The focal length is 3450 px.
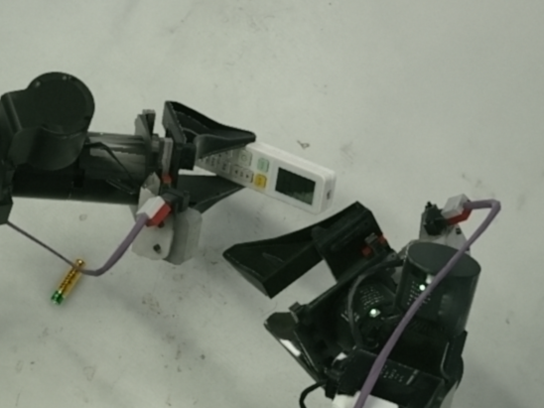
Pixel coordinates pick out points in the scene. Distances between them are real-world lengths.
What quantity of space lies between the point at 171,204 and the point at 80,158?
0.102 metres

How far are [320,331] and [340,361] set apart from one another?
0.115 meters

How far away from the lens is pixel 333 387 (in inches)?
99.71

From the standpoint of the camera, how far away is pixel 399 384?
251.0 centimetres

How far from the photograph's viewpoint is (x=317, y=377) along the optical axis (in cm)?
270.0

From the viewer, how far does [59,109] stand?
268.8 cm

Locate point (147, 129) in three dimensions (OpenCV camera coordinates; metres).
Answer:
(-0.100, -0.060, 2.772)

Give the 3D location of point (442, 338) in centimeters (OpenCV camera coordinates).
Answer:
(12.6, 9.9, 255.1)

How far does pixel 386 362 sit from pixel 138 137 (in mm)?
356

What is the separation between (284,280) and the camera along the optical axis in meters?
2.641

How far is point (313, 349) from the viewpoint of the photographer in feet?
8.743

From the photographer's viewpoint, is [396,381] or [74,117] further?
[74,117]

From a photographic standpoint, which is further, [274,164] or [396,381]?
[274,164]

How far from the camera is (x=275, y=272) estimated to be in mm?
2632

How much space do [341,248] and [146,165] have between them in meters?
0.198

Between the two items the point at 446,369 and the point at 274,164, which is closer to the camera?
the point at 446,369

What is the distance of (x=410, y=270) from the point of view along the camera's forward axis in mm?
2559
